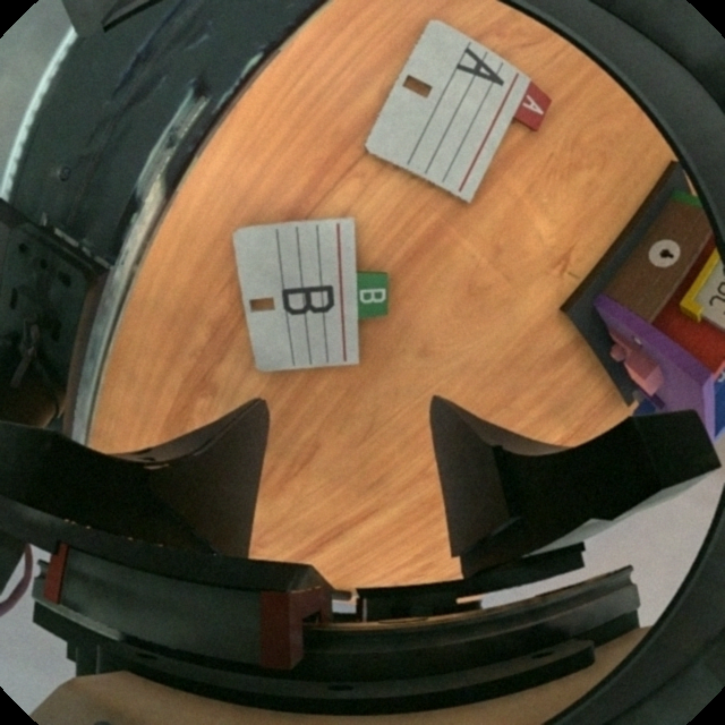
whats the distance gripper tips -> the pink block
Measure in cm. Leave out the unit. 18.4
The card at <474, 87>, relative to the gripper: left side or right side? right
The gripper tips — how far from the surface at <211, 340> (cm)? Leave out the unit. 9.7
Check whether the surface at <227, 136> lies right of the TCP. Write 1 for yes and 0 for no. 0
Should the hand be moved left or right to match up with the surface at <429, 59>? right
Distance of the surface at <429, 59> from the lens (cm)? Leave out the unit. 11.2
